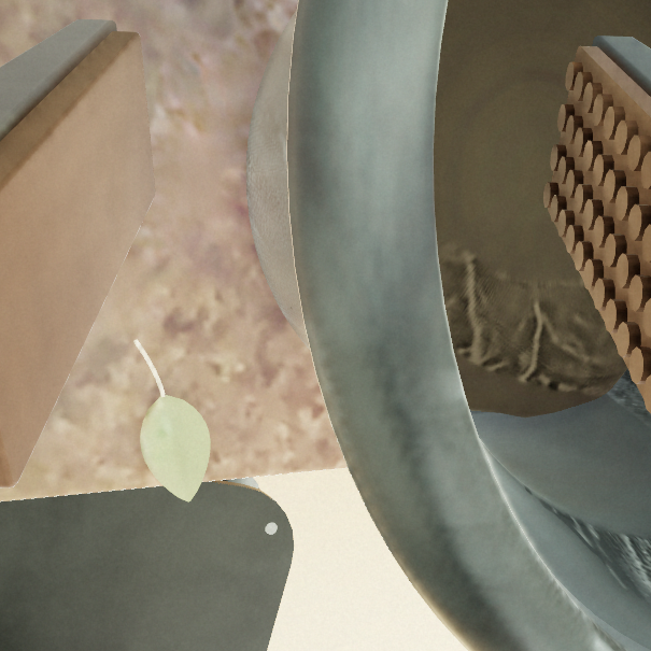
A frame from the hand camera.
The spot at (612,471) — depth?
Answer:
About 20.3 cm
Depth of the spot at (549,299) from the viewer?
Answer:
About 22.8 cm
Depth of the green leaf near (165,439) from the viewer?
Answer:
About 21.9 cm
quick q: the spot at (518,255) farther from cam than the spot at (310,215)?
Answer:
Yes
Depth reading at the spot at (513,539)?
Answer:
About 10.1 cm
If I'm looking through this camera, how far away is the spot at (451,558)?
Answer:
About 10.0 cm
Give me the depth of the spot at (109,125).
Answer:
About 8.0 cm
